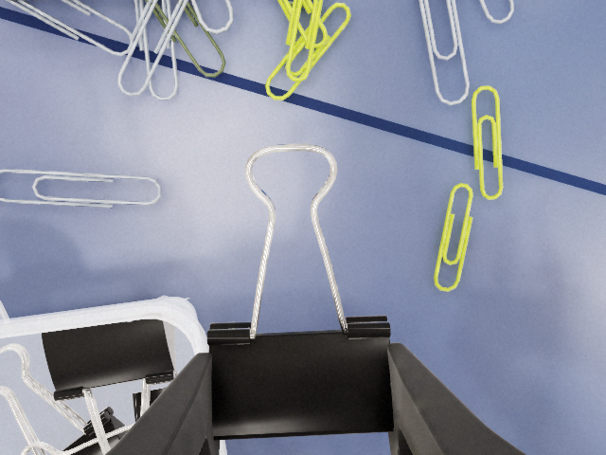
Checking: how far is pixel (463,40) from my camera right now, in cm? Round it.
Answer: 16
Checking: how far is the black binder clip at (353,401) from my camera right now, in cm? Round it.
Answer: 10
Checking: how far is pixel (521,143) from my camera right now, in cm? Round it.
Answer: 16
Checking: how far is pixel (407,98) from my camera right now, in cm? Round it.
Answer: 16
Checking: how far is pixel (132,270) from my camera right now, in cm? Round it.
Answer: 17
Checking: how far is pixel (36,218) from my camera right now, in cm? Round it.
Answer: 17
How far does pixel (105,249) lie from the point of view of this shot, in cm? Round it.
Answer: 17
